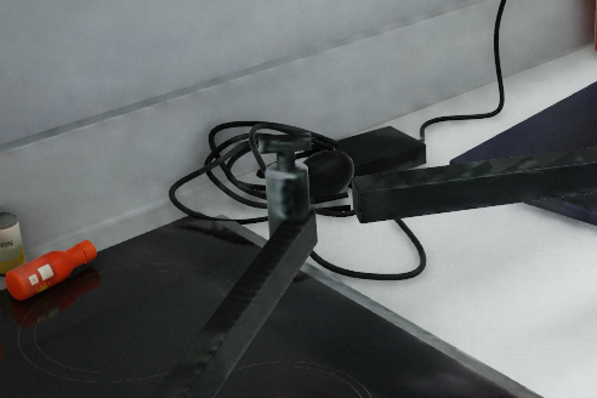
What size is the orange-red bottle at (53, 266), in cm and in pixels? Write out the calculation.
True span: about 8.2 cm
Endpoints: (8, 289), (94, 246)
Span in pixels = sqrt((94 - 8)^2 + (289 - 246)^2) = 96 px
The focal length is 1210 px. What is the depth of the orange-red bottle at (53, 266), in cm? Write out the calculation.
Distance from the camera = focal length * true span / span in pixels = 1210 * 8.2 / 96 = 103.4 cm
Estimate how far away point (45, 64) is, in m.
1.071
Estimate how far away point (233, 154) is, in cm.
115.4
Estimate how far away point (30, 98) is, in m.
1.072
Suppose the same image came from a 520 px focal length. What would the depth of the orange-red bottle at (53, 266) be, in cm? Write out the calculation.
Distance from the camera = focal length * true span / span in pixels = 520 * 8.2 / 96 = 44.4 cm
